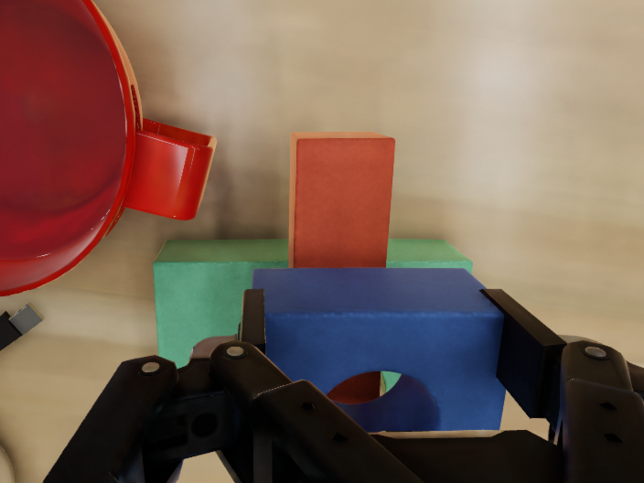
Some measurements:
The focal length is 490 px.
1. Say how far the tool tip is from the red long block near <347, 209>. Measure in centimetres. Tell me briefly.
Close to 4.0 centimetres.
